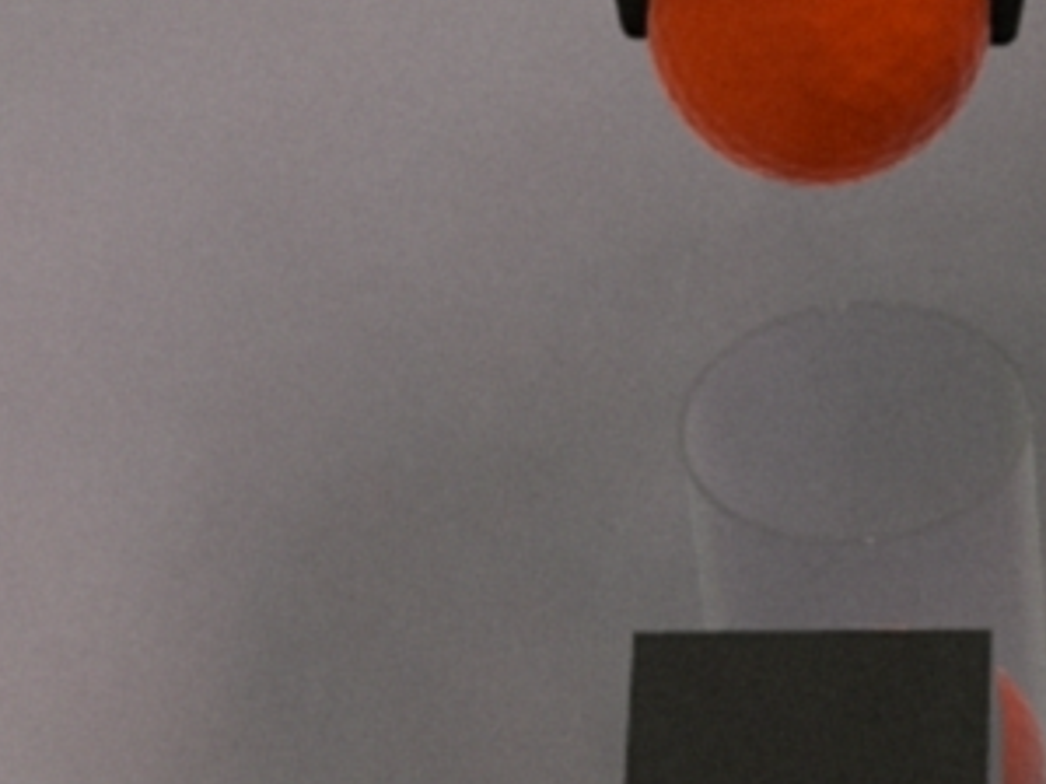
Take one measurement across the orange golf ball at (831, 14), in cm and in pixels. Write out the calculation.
Real size ≈ 4.2 cm
Endpoints: (647, 14), (989, 14)
Apparent size = 989 − 647 = 342 px
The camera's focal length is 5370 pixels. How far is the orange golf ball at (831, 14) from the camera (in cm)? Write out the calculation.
Distance = focal length × real size / apparent size = 5370 × 4.2 / 342 = 65.9 cm
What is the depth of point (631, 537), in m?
0.885
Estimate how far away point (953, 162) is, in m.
0.940
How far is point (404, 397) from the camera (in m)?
0.920
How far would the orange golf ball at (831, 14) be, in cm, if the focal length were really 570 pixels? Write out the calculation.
Distance = focal length × real size / apparent size = 570 × 4.2 / 342 = 7.0 cm
